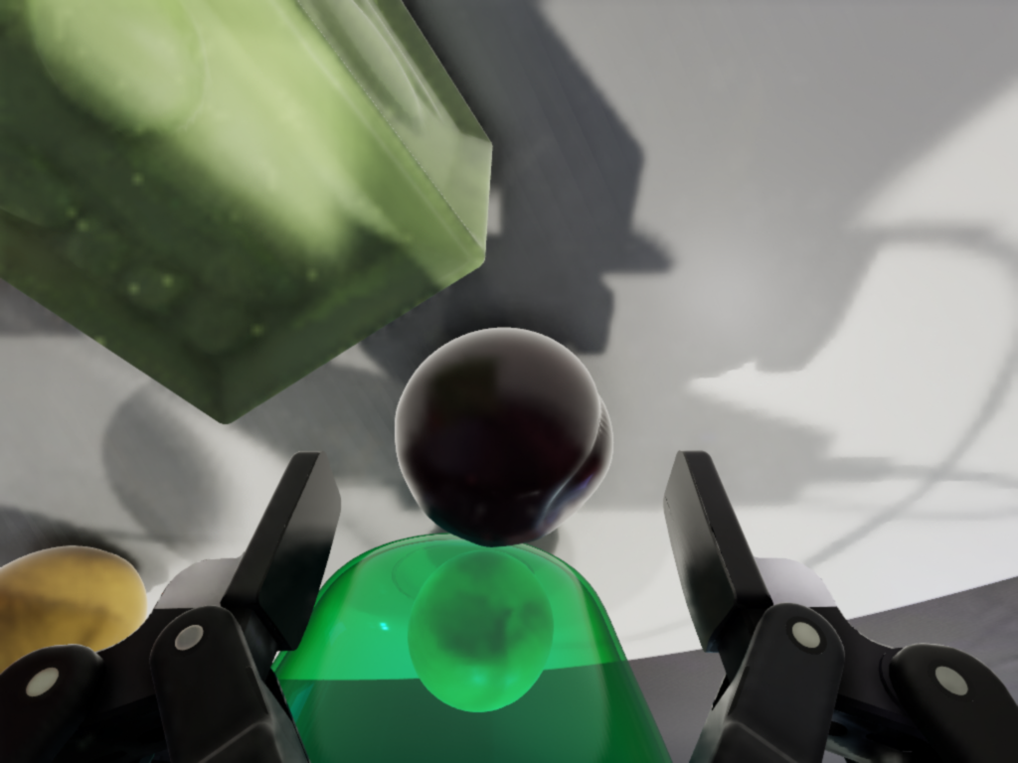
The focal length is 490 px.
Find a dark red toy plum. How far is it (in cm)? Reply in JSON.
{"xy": [505, 443], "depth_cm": 9.4}
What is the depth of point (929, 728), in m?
0.069
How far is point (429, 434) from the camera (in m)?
0.099
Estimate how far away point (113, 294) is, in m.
0.067
